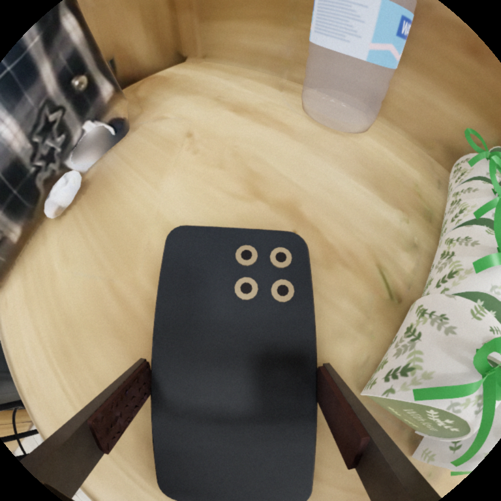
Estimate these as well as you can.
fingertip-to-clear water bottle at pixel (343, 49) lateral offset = Right 8.4 centimetres.
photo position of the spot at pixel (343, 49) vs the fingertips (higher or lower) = Higher.
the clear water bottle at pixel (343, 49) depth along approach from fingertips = 1.1 centimetres.
